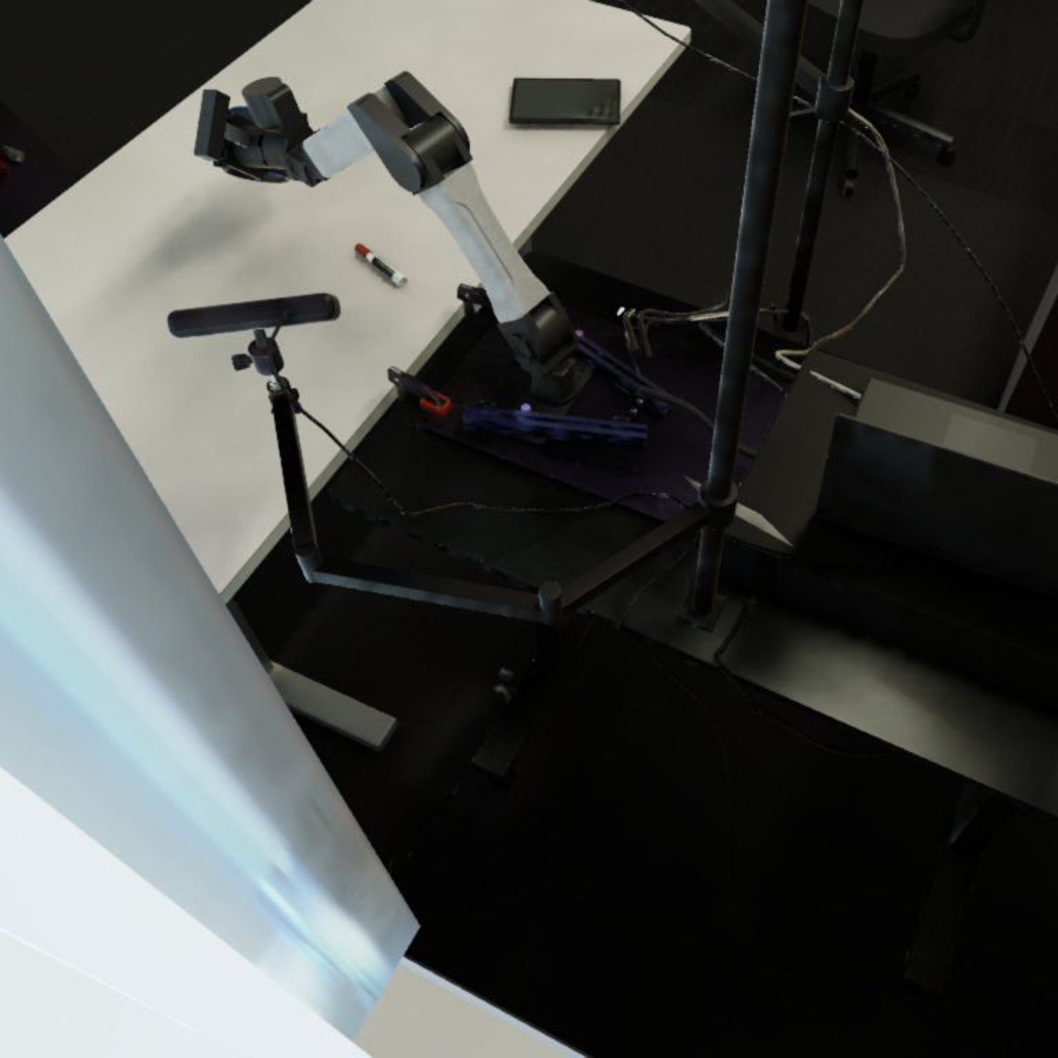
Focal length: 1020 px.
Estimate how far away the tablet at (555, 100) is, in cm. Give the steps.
Real span ≈ 20.5 cm
Endpoints: (511, 100), (621, 102)
Apparent span = √((621 - 511)² + (102 - 100)²) = 110 px
Distance = focal length · real span / apparent span = 1020 · 20.5 / 110 = 190.1 cm
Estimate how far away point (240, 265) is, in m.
1.66
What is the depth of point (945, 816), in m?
2.02
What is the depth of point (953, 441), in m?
1.31
